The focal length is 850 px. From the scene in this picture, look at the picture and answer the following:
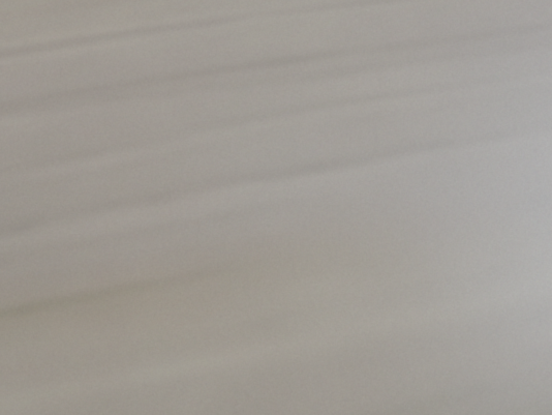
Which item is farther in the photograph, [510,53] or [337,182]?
[510,53]

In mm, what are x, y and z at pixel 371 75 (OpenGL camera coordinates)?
(37, 51, -325)

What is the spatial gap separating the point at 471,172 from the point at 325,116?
2.27 inches

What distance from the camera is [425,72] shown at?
0.33 metres

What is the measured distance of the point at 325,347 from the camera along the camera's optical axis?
0.864ft

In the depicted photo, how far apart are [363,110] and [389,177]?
32mm

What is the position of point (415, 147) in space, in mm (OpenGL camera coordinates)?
(50, 22, -305)

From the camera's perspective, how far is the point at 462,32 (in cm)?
33.7

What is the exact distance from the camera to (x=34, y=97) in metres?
0.32

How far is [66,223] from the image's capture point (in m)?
0.29

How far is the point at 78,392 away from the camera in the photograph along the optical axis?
0.842ft

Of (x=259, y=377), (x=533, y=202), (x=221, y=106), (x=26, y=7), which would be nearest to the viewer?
(x=259, y=377)

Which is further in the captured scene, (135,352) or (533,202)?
(533,202)

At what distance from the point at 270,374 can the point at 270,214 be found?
0.06 metres

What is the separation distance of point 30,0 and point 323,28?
120mm

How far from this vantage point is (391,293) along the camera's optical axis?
0.896ft

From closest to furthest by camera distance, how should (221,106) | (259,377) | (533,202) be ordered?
(259,377) → (533,202) → (221,106)

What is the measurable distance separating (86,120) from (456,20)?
0.15m

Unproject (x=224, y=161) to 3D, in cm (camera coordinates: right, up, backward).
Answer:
(-1.8, 1.6, -30.3)

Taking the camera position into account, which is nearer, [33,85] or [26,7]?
[33,85]

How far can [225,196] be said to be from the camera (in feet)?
0.97

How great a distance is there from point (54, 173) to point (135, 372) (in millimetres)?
82

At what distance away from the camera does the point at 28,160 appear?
0.30 metres
